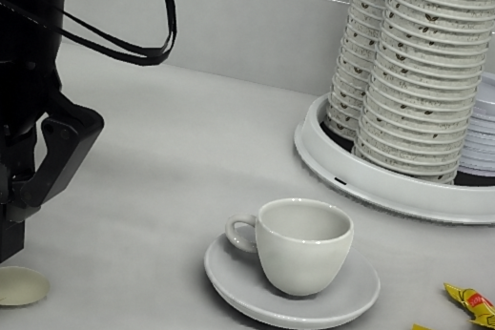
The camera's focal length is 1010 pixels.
Please work out how wide the small white cup located at column 291, row 258 is. I need it in cm. No need to be exact. Spell it out.
=> Seven centimetres
For the small white cup located at column 291, row 258 and the white round tray, which is farther from the camera?
=> The white round tray
